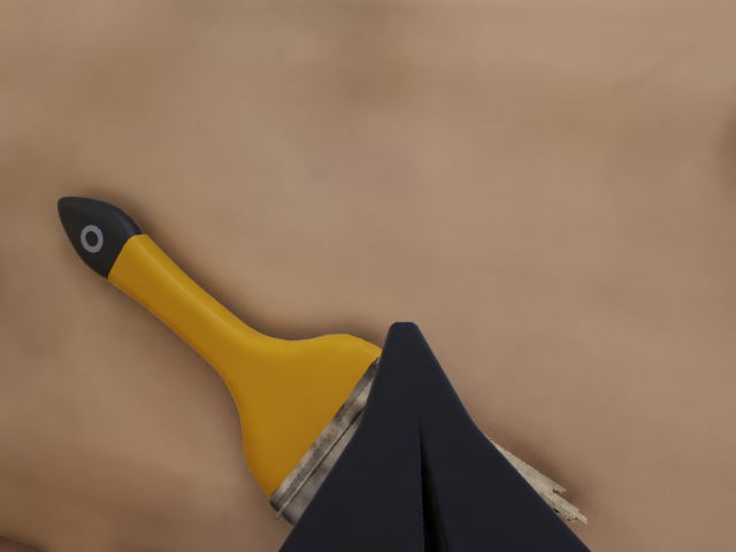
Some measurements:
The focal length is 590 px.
Operator: Test item: indicate whether pixel (549, 336) is located left or right of the gripper.
Robot: right
Operator: Would the paint brush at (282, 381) remain out ahead of the end effector after it moves 0.1 m forward? (yes/no)
Robot: no
Operator: Does the paint brush lie on the left-hand or right-hand side of the gripper?
Robot: left
Operator: Check whether pixel (296, 248) sits less than 0.14 m away from the jaw tips. (yes/no)
Robot: yes
Operator: From the tips of the fingers, how far is it to pixel (512, 85) (metres)?
Robot: 0.11 m
